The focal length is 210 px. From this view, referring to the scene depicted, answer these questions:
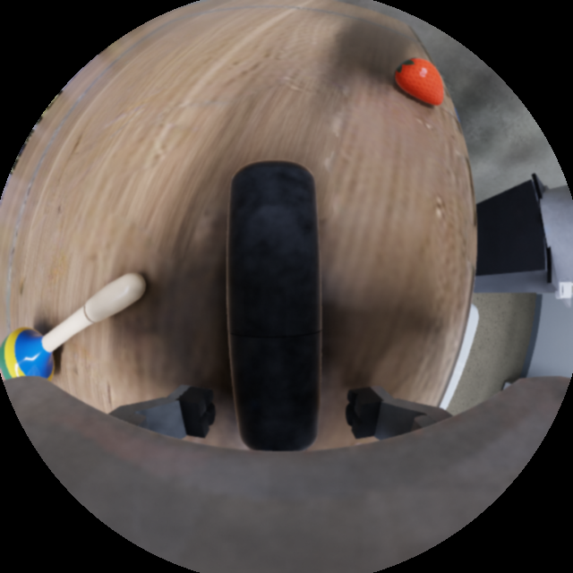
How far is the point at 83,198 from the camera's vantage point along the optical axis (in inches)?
3.60

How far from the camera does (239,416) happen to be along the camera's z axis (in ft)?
0.256

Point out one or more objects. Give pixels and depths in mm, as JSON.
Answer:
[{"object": "black rounded box", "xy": [257, 195], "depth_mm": 75}, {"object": "colourful toy maraca", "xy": [120, 295], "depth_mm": 77}, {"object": "red strawberry", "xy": [423, 97], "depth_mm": 91}]

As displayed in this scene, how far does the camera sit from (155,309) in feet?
0.302

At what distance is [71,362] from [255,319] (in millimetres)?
162

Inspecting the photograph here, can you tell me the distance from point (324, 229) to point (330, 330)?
0.159 feet

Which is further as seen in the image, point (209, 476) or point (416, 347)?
point (416, 347)

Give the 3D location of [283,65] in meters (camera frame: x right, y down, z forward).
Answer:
(-0.003, -0.180, 0.099)

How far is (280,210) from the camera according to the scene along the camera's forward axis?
7.5cm

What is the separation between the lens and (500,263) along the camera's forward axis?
0.637 ft

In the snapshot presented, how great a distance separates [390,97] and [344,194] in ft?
0.389

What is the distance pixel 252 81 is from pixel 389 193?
0.426 ft

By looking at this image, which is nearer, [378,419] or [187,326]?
[378,419]

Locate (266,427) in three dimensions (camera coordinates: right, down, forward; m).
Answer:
(-0.008, 0.059, 0.073)

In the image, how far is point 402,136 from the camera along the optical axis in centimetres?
9.9

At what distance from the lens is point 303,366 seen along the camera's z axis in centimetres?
7.5

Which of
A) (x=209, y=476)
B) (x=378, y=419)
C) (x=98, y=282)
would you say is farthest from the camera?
(x=98, y=282)

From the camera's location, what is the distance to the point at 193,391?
0.072 meters
